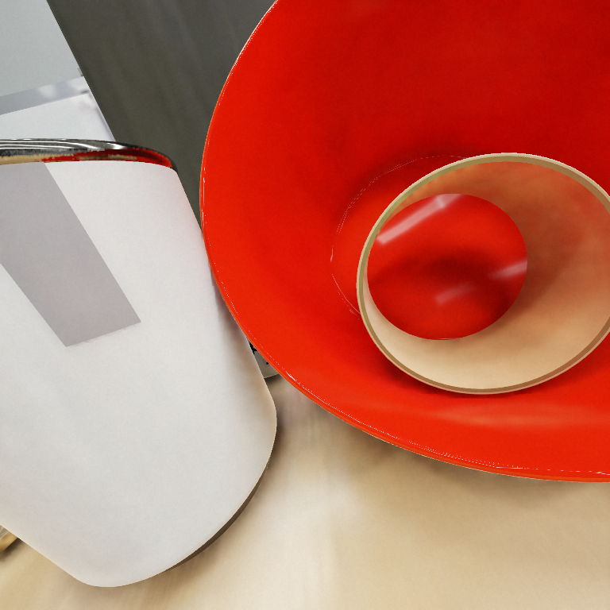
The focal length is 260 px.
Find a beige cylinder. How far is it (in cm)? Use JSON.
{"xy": [544, 306], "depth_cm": 8.5}
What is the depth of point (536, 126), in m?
0.10
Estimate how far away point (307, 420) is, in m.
0.10
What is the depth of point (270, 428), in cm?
8.4
